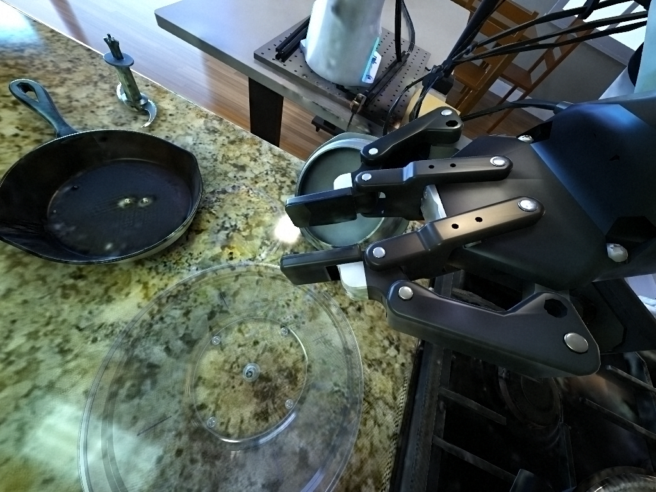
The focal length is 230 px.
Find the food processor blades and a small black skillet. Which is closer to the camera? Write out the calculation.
Food processor blades: pixel (135, 98), depth ~ 29.7 cm
Small black skillet: pixel (126, 210), depth ~ 24.3 cm
Depths: 24.3 < 29.7
Answer: small black skillet
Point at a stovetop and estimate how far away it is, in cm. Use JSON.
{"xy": [434, 396], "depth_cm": 22.8}
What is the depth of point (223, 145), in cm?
32.1
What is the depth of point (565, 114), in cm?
9.4
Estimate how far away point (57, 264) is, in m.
0.211
